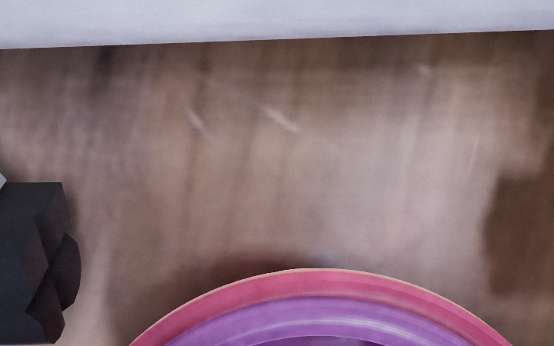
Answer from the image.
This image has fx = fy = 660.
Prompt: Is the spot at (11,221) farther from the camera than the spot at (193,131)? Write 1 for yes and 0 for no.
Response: 0

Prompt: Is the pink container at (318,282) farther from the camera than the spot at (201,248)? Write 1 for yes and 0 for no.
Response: 0

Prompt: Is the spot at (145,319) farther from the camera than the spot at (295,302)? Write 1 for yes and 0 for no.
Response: 1

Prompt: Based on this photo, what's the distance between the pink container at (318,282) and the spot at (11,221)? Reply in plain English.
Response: The distance is about 0.042 metres.

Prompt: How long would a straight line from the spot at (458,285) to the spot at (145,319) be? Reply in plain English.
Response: My estimate is 0.059 metres.

